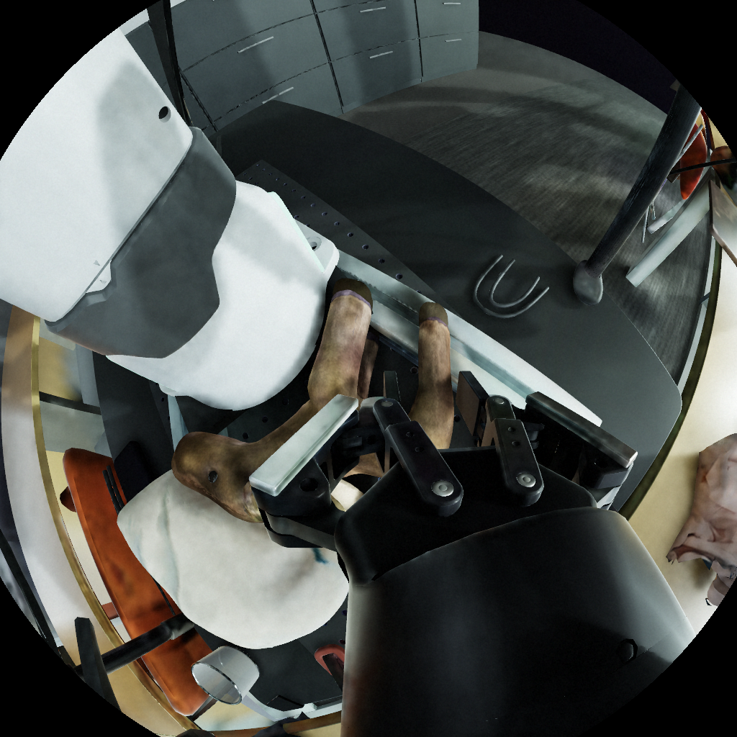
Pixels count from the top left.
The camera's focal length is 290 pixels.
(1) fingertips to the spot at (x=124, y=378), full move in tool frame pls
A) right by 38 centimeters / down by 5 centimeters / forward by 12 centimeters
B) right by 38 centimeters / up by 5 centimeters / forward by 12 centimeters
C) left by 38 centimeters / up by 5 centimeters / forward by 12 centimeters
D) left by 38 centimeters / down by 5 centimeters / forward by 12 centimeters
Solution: D
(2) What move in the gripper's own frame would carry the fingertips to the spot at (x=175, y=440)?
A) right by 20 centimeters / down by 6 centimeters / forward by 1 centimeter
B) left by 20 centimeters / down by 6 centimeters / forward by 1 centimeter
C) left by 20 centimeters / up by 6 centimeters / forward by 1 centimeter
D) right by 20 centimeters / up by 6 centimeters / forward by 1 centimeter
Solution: B
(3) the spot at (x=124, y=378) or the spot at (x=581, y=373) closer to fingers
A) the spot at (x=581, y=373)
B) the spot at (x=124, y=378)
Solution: A
